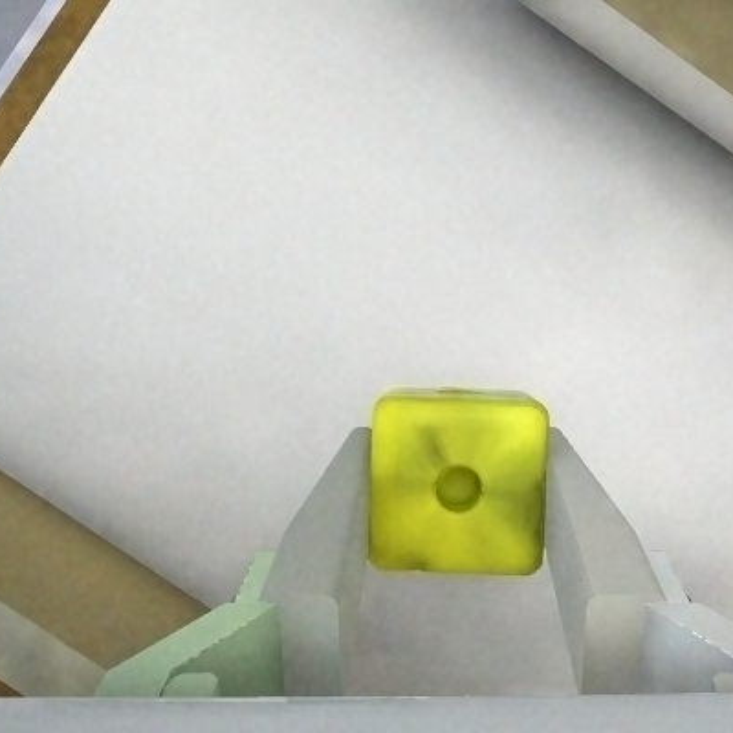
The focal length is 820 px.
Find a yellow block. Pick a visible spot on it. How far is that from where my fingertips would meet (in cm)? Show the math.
Where the fingertips would meet: at (455, 465), depth ≈ 18.3 cm
Yellow block: at (460, 444), depth ≈ 15.9 cm
Forward = object depth - fingertip depth = 15.9 - 18.3 = -2.4 cm
Right of the fingertips ≈ 0.1 cm
Down from the fingertips ≈ -0.7 cm
Distance = sqrt(forward^2 + right^2 + down^2) = sqrt((-2.4)^2 + 0.1^2 + (-0.7)^2) = 2.5 cm
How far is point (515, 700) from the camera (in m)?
0.084
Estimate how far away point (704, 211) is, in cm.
26.3
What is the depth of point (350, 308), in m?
0.262
